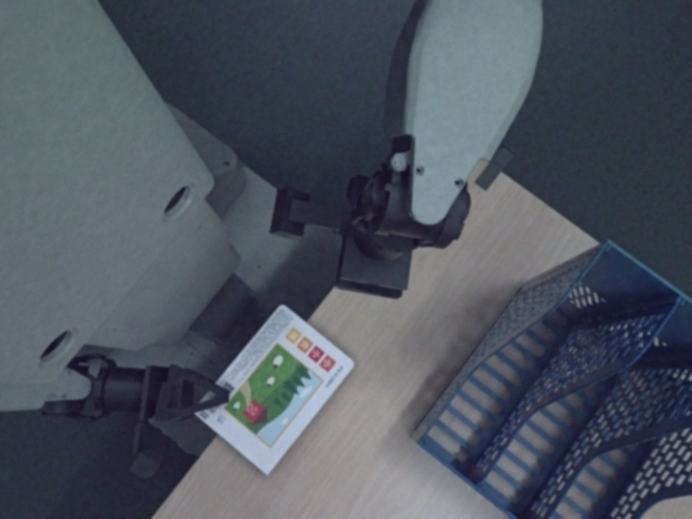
Between the spot at (516, 493) and the spot at (428, 201), the one more in the foreground is the spot at (428, 201).
The spot at (514, 233) appears at a camera distance of 88.3 cm.
From the lens, the white book at pixel (261, 402) is about 82.8 cm away.
The estimated depth of the spot at (37, 334) from the camera is 37.6 cm.
Of the spot at (656, 233) and the spot at (553, 229), the camera is closer to the spot at (553, 229).
The 3D distance between the spot at (656, 233) and the spot at (37, 334) comes to 148.7 cm.
Measured from the camera, the spot at (393, 505) is 81.9 cm away.
Measured in 3D, the distance from the spot at (514, 233) to the white book at pixel (261, 402) is 40.6 cm.
